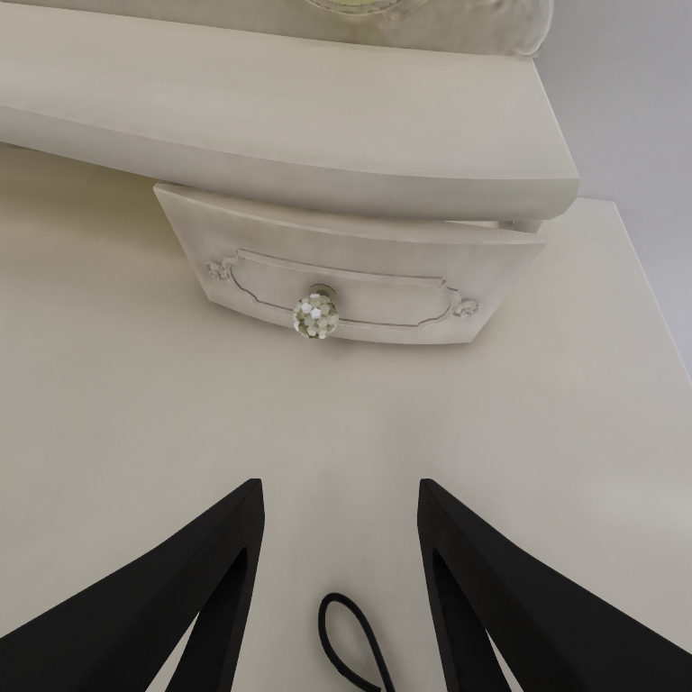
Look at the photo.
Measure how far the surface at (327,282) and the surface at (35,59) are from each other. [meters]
~0.181 m.
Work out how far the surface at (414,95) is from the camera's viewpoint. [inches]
~6.3 in.
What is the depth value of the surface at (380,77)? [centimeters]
~17.1 cm.
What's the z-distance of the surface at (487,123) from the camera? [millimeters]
~142 mm.
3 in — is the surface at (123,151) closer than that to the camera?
No.
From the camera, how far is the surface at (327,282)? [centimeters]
~15.8 cm.
